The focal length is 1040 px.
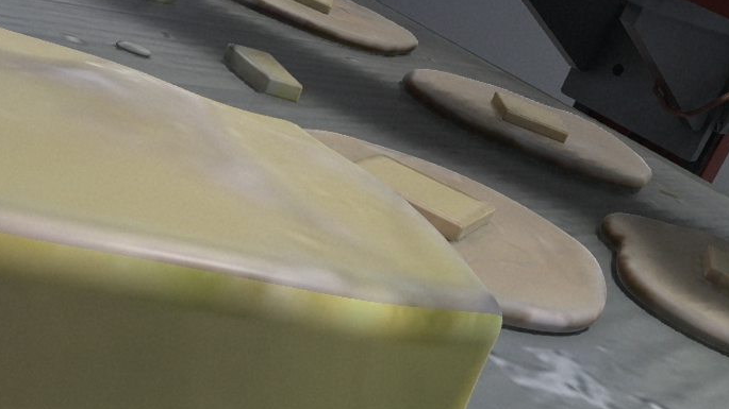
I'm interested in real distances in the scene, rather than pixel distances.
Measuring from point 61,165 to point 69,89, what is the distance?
0.087ft

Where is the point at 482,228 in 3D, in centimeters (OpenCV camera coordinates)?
(3.1, 0.6, 27.4)

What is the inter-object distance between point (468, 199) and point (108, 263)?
18.1 centimetres

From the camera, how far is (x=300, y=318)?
116 mm

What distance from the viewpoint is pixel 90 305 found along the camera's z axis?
4.11 inches

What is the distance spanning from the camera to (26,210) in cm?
10.2

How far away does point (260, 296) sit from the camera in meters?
0.112

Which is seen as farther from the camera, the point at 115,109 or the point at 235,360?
the point at 115,109

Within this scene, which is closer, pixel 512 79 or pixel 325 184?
pixel 325 184

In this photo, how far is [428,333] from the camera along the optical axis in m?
0.126

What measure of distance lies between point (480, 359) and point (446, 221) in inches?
4.87

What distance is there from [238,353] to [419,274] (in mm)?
28

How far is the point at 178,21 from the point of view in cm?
38.2

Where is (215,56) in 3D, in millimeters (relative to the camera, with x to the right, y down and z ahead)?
(-51, -50, 356)

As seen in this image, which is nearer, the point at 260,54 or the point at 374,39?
the point at 260,54

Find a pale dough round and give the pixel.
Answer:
[451,90]

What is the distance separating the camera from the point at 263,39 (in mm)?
409

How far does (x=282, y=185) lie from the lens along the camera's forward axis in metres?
0.139
